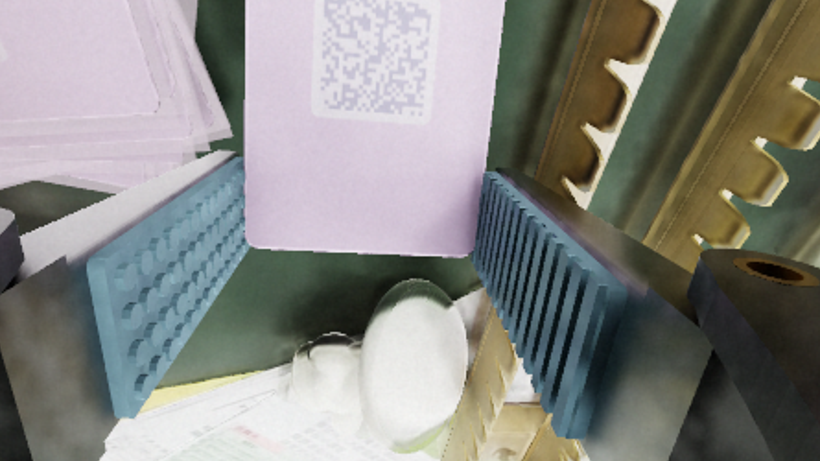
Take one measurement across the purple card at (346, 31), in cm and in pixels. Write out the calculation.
Physical size ≈ 5.4 cm
Opposite edges: (245, 27), (500, 38)
Size in the image = √((500 − 245)² + (38 − 27)²) = 255 px
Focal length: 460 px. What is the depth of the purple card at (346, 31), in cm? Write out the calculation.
Distance = focal length × physical size ÷ size in the image = 460 × 5.4 ÷ 255 = 9.7 cm
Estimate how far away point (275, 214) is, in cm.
10.3
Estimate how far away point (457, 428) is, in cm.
20.2
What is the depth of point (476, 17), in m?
0.098
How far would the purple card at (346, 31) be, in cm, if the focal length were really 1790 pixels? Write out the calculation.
Distance = focal length × physical size ÷ size in the image = 1790 × 5.4 ÷ 255 = 37.9 cm
